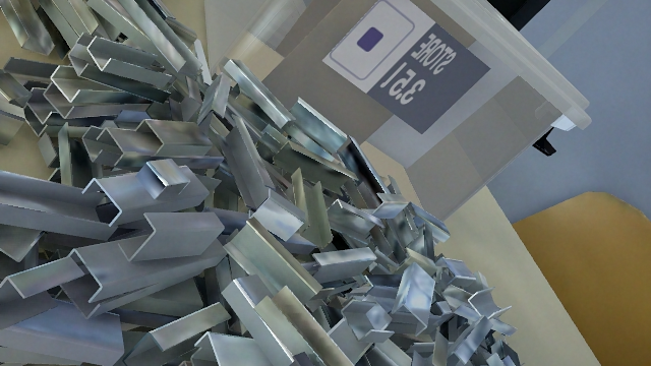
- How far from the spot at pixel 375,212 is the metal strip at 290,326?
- 163 mm
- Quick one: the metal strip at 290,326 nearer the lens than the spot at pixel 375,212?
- Yes
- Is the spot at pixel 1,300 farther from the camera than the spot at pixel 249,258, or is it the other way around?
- The spot at pixel 249,258
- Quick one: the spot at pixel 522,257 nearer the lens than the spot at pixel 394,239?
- No
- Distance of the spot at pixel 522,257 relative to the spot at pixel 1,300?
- 538 mm
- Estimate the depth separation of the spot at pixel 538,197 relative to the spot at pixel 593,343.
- 372 mm
